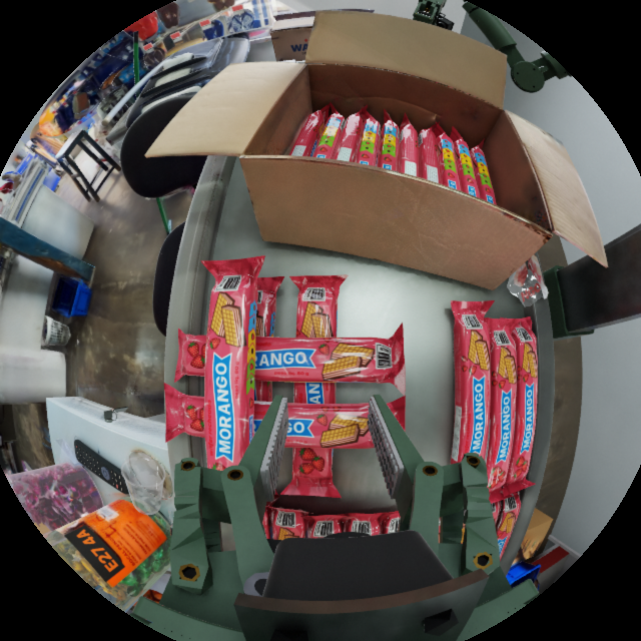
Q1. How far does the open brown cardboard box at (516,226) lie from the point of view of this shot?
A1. 6.2 in

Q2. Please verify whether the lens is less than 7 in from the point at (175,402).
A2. No

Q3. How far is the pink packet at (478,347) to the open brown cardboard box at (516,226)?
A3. 5.2 in

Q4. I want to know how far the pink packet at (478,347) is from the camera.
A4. 8.9 in

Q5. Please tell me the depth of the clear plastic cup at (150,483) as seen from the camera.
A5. 10.1 in

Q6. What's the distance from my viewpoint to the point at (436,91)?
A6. 8.2 in

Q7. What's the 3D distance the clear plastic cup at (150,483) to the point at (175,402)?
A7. 8.5 in

